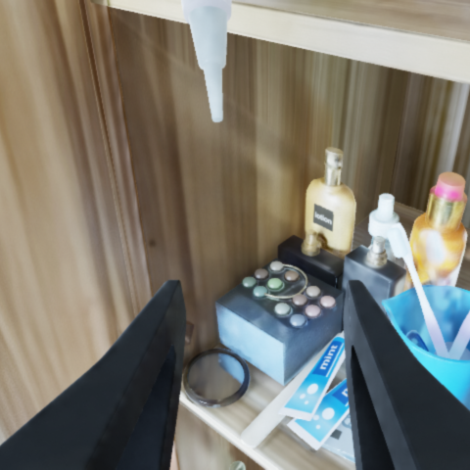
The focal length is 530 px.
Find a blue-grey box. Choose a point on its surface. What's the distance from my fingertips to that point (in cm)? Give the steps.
Where the fingertips would meet: pixel (264, 297), depth ~ 12.8 cm
Blue-grey box: pixel (272, 313), depth ~ 55.9 cm
Ahead = object depth - fingertip depth = 55.9 - 12.8 = 43.1 cm
Right of the fingertips ~ -0.4 cm
Down from the fingertips ~ 6.8 cm
Total distance = sqrt(ahead**2 + right**2 + down**2) = sqrt(43.1**2 + (-0.4)**2 + 6.8**2) = 43.6 cm
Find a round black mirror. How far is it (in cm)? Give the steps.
Location: (219, 389)
Edges: (183, 378), (249, 378)
Size in the image = 249 - 183 = 66 px
Real size ~ 6.9 cm
Distance = focal length * real size / size in the image = 530 * 6.9 / 66 = 55.4 cm
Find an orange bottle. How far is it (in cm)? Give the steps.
Location: (435, 252)
Edges: (436, 285), (440, 174)
Size in the image = sqrt((440 - 436)**2 + (285 - 174)**2) = 111 px
Real size ~ 11.3 cm
Distance = focal length * real size / size in the image = 530 * 11.3 / 111 = 54.0 cm
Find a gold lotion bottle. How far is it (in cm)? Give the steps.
Location: (329, 219)
Edges: (305, 200), (356, 204)
Size in the image = sqrt((356 - 305)**2 + (204 - 200)**2) = 51 px
Real size ~ 6.1 cm
Distance = focal length * real size / size in the image = 530 * 6.1 / 51 = 63.4 cm
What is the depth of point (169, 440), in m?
0.115
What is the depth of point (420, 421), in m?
0.078
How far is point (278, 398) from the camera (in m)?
0.541
